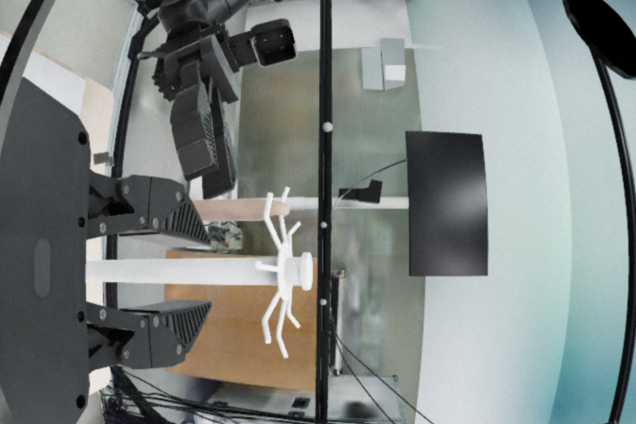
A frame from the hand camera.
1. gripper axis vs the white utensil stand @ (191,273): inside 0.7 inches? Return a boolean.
True
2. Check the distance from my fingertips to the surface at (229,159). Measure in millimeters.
It measures 121 millimeters.
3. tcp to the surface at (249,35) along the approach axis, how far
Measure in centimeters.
Still 9.2 centimeters.
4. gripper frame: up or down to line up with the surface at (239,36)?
You'd move up.
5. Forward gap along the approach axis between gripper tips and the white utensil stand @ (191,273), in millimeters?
Roughly 13 millimeters ahead of the tips.
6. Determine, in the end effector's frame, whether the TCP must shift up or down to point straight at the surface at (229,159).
The gripper should go up.
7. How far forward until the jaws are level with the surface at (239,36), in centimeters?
Approximately 9.4 centimeters.
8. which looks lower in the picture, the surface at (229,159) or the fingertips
In the picture, the fingertips appear lower than the surface at (229,159).
